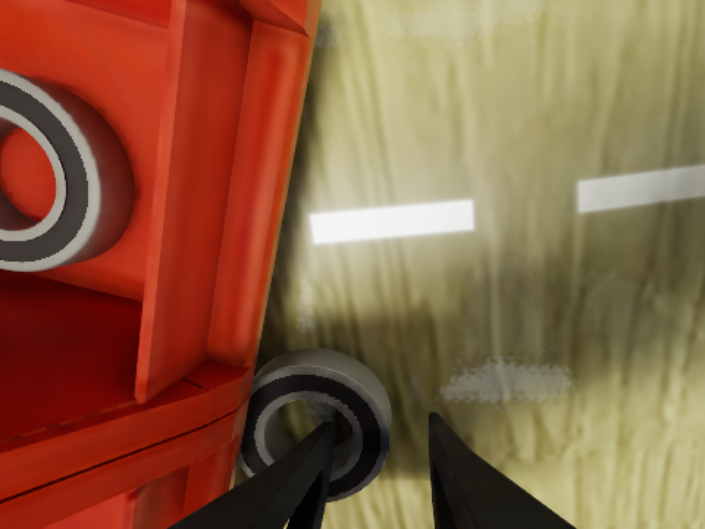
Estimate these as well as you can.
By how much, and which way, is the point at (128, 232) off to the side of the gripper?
left by 8.1 cm
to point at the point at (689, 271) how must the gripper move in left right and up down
right by 10.4 cm and up by 5.6 cm
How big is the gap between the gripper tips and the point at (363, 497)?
4.0 cm
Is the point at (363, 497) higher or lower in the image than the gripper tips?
lower
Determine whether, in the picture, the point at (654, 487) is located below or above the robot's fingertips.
below
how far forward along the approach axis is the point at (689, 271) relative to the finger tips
0.9 cm
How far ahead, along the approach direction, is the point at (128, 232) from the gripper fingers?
0.7 cm
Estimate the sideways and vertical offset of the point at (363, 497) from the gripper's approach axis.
left by 0.8 cm and down by 3.8 cm
